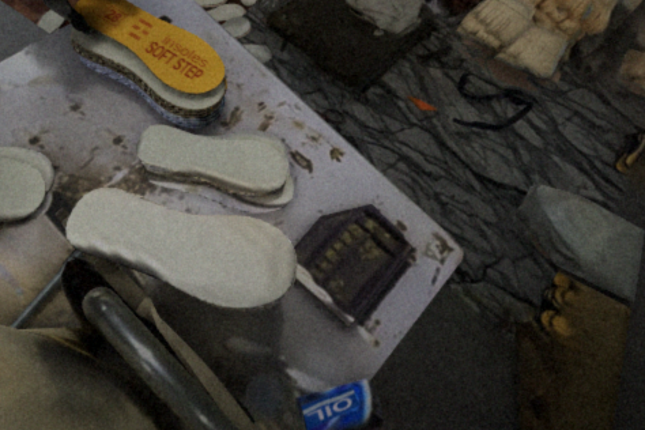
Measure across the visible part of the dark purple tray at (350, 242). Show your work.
Physical span ~ 13.0 cm
Edges: (312, 296), (384, 216)
Span in the image = sqrt((384 - 312)**2 + (296 - 216)**2) = 108 px
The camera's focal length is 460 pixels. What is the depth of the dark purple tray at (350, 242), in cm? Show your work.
Depth = focal length * physical span / span in the image = 460 * 13.0 / 108 = 55.4 cm
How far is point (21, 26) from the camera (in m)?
1.087
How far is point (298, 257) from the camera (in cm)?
51.0
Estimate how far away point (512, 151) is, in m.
1.599
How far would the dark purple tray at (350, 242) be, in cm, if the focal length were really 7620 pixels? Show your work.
Depth = focal length * physical span / span in the image = 7620 * 13.0 / 108 = 917.2 cm
